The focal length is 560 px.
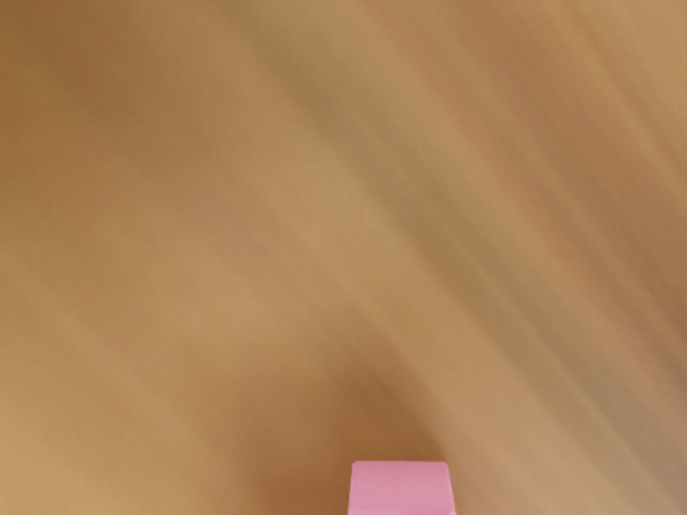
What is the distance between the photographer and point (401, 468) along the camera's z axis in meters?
0.116

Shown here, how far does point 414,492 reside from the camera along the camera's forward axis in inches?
4.26

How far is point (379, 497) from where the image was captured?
10.7cm

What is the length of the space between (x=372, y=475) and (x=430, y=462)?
0.013 meters

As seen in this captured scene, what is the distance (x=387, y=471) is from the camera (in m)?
0.115

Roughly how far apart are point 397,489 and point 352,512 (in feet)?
0.034

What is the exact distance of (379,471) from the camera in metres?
0.115

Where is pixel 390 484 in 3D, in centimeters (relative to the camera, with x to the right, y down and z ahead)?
(0.9, 4.5, 11.1)

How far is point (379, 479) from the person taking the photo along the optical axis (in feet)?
0.368

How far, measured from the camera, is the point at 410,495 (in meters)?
0.107

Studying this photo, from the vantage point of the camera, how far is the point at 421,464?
4.60 inches

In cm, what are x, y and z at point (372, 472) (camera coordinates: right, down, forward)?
(0.6, 4.4, 11.5)

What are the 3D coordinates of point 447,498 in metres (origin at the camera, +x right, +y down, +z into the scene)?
(0.020, 0.046, 0.106)

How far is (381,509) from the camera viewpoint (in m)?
0.104
